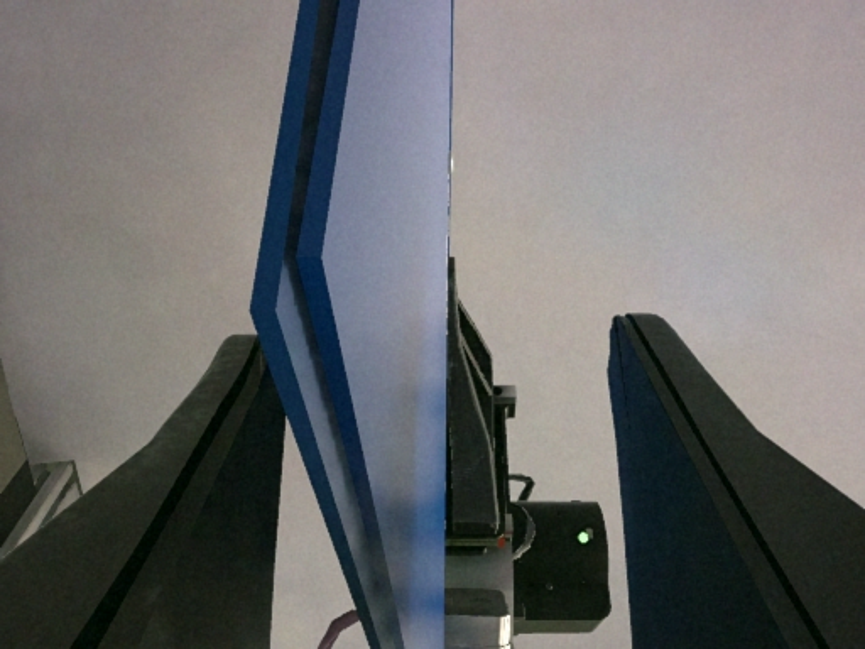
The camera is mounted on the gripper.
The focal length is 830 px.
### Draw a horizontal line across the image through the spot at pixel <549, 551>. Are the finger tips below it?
no

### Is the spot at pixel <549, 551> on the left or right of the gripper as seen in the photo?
right

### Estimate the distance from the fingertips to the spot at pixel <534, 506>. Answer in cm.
around 38.1 centimeters

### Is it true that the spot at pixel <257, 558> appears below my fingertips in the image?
yes

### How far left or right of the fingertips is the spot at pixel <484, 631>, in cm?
1.7 centimeters to the right

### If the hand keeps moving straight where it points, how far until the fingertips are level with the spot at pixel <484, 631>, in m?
around 0.154 meters

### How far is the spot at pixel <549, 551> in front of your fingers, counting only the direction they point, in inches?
around 10.4 inches

